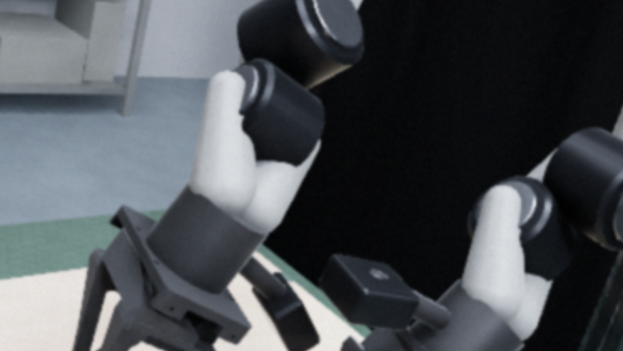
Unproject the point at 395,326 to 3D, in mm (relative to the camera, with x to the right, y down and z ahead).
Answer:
(46, 83, 475)

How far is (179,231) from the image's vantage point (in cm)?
50.2

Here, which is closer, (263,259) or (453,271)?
(263,259)

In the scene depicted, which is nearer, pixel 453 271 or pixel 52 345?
pixel 52 345

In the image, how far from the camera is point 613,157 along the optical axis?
0.52 m

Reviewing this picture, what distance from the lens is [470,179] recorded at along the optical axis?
2077 millimetres

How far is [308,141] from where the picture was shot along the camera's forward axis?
0.53 metres

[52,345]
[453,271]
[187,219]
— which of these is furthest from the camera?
[453,271]

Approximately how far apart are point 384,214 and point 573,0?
73.3cm

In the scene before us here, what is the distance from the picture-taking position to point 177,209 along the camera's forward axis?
508mm

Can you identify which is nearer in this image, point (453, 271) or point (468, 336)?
point (468, 336)

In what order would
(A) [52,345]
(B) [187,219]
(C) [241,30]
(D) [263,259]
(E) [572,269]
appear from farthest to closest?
(E) [572,269] → (D) [263,259] → (A) [52,345] → (C) [241,30] → (B) [187,219]

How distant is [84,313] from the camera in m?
0.54

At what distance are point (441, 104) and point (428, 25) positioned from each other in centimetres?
19.7

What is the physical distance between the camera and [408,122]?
219.1cm

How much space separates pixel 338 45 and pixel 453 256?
1.64 m

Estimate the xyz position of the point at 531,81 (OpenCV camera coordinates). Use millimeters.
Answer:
(503, -216, 1961)

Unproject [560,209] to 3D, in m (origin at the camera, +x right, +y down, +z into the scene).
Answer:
(0.158, 0.022, 0.544)

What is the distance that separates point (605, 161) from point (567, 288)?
4.747ft

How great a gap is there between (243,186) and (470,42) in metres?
1.63

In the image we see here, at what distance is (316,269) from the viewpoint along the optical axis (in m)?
2.48

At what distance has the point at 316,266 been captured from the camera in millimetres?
2480

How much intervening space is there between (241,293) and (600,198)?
1.719ft
